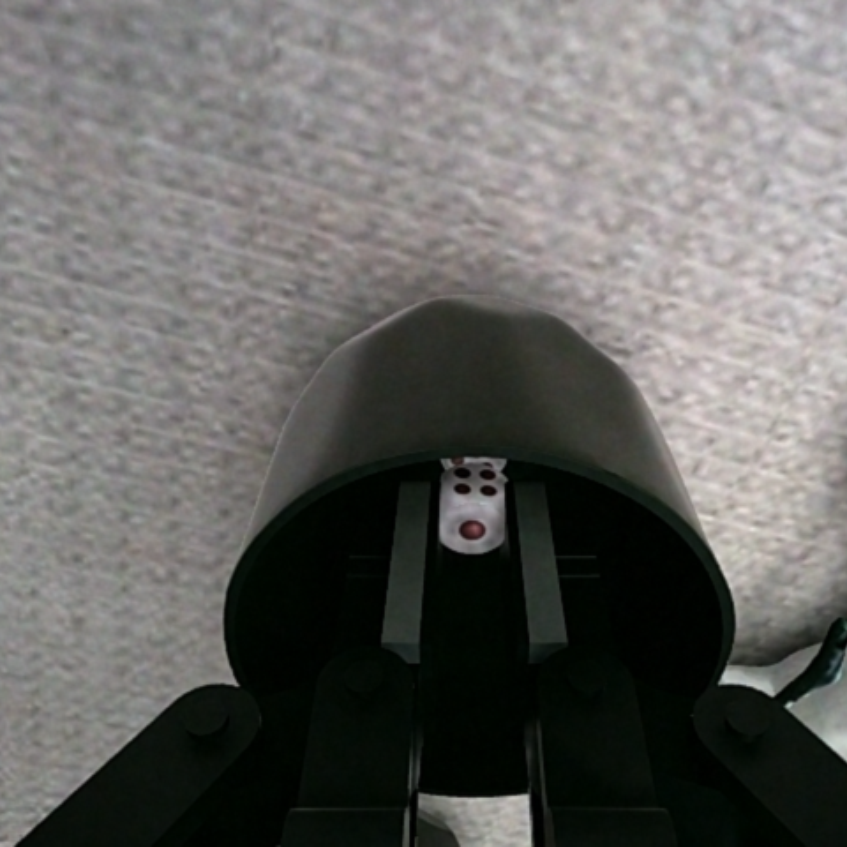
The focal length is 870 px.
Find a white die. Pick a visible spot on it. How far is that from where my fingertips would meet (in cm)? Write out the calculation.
Where the fingertips would meet: at (471, 549), depth ≈ 14.4 cm
White die: at (473, 510), depth ≈ 13.7 cm
Forward = object depth − fingertip depth = 13.7 − 14.4 = -0.7 cm
Right of the fingertips ≈ 0.0 cm
Down from the fingertips ≈ -0.7 cm
Straight-line distance = √(forward² + right² + down²) = √((-0.7)² + 0.0² + (-0.7)²) = 1.0 cm
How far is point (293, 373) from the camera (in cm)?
18.0
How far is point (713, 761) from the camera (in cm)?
9.9
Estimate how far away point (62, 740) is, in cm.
25.0
